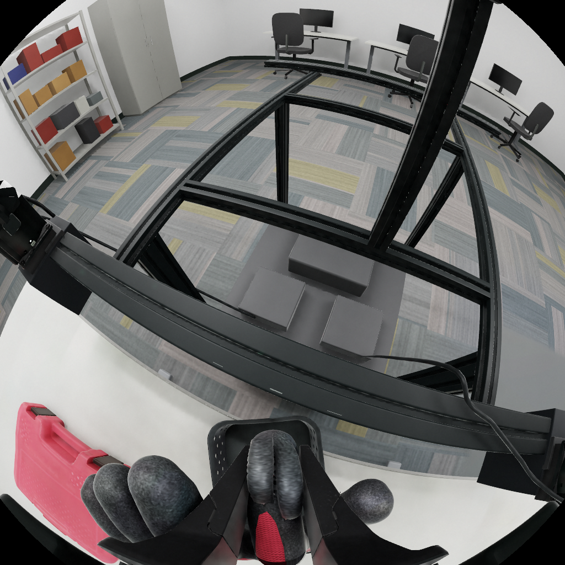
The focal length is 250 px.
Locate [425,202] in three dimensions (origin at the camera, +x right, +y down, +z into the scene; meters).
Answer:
(1.064, -0.592, 1.542)

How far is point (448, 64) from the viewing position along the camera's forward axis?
0.228ft

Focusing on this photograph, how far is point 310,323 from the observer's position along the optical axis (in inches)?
22.36

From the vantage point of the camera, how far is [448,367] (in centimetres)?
14.8

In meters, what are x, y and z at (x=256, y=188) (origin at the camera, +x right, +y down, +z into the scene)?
(-0.178, -0.638, 1.573)

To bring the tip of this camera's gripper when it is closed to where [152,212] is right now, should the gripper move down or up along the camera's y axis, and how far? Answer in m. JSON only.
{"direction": "up", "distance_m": 0.165}

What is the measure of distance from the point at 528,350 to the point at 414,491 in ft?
5.379

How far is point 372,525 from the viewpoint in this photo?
0.222 m

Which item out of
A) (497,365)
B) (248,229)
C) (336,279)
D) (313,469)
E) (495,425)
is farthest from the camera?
(248,229)

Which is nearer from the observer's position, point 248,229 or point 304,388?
point 304,388

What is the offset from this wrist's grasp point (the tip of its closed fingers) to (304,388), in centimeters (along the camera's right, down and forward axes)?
(1.7, -1.2, 5.4)

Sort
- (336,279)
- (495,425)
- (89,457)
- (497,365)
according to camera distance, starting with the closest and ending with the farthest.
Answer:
(495,425) < (497,365) < (89,457) < (336,279)

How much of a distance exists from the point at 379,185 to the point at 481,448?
70.69 inches

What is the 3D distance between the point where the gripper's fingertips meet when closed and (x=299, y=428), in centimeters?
24.2

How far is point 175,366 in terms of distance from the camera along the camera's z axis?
41.26 inches

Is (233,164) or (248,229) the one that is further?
(233,164)

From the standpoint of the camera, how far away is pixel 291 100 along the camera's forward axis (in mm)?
417

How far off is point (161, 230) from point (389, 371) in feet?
5.047

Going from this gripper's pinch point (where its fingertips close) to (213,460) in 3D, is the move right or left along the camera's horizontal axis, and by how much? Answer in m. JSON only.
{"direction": "left", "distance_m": 0.082}

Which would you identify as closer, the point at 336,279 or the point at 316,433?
the point at 316,433

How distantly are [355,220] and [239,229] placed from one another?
2.310 feet

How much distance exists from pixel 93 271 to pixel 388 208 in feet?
0.926

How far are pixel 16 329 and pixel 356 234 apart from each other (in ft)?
2.595

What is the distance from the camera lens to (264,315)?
1.762 ft

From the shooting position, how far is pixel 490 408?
132 millimetres

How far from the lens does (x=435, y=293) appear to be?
3.972 feet

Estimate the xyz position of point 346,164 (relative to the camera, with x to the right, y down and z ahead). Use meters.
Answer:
(0.499, -0.914, 1.709)
